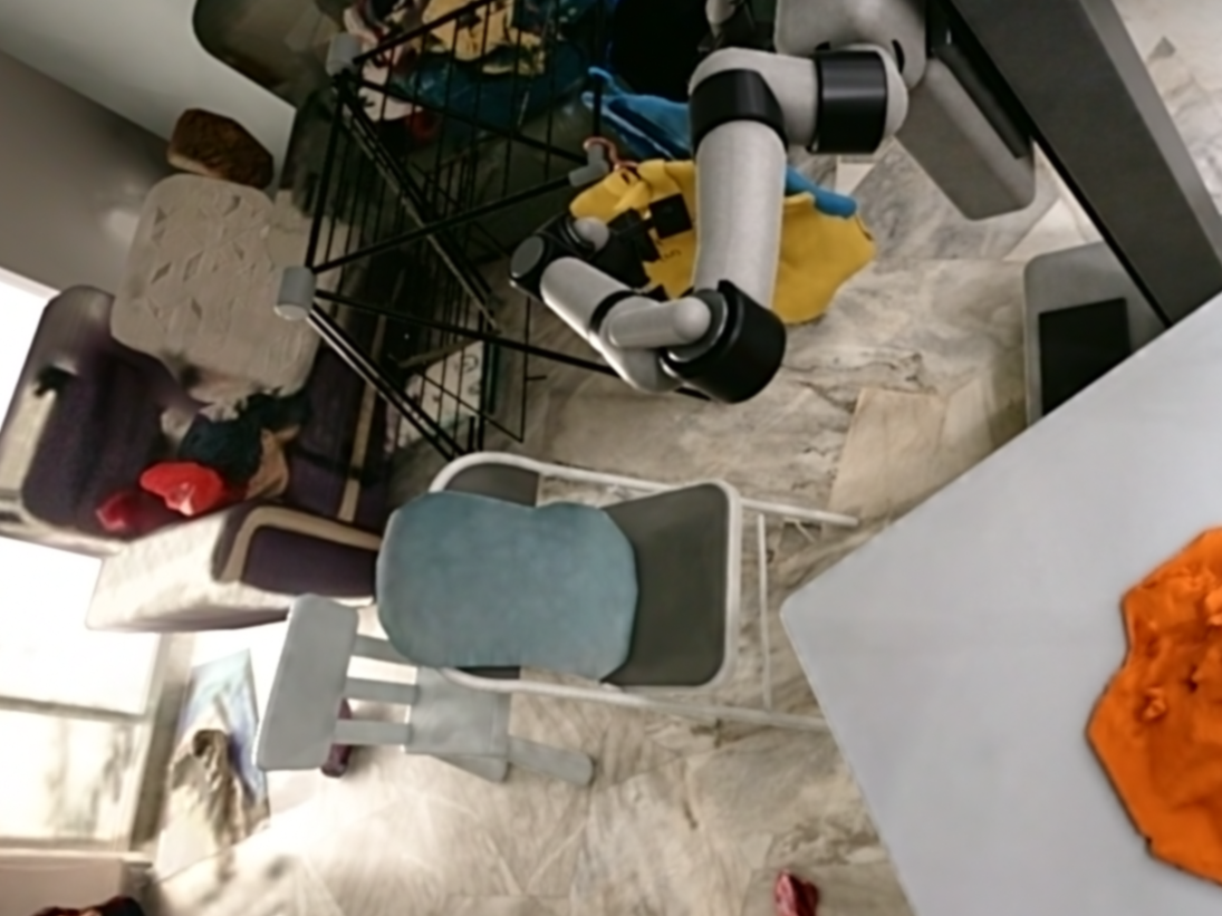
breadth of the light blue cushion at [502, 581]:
0.27 m
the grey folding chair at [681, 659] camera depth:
1.74 m
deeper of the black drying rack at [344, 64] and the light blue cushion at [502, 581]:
the black drying rack
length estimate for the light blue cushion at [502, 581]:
0.46 m
